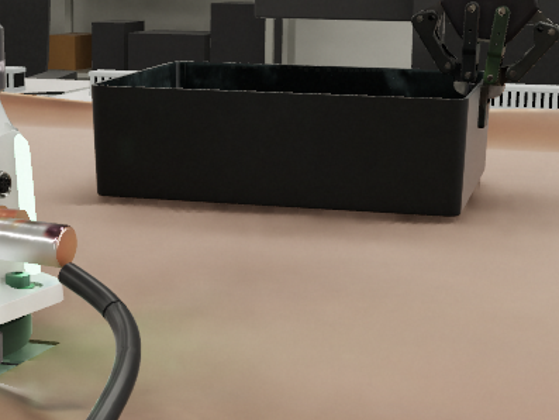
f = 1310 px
Say the depth of the black box at (387, 130). [inches]
Answer: 41.5
Can you tell how far the spot at pixel (95, 199) is from the camera? [inches]
Answer: 44.4
camera to the spot at pixel (321, 188) distance pls
[inches]
Answer: 42.4
I'd like the distance from the camera to the spot at pixel (242, 95). [inches]
Answer: 42.4
The spot at pixel (468, 37) and the spot at pixel (27, 100): how much farther off is the second one? [inches]
Answer: 23.9
Find the depth of the spot at pixel (449, 231). [inches]
Answer: 39.8
